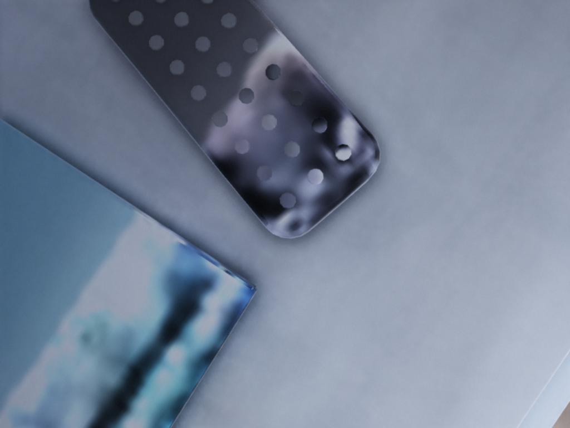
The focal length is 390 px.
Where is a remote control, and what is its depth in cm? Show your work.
Pixel: (289, 151)
Endpoints: (184, 128), (288, 40)
Size in the image = sqrt((288 - 184)^2 + (128 - 40)^2) = 136 px
True size: about 5.5 cm
Depth = focal length * true size / size in the image = 390 * 5.5 / 136 = 15.8 cm
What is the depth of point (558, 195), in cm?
15.9
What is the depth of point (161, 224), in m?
0.172
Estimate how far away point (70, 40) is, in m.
0.186
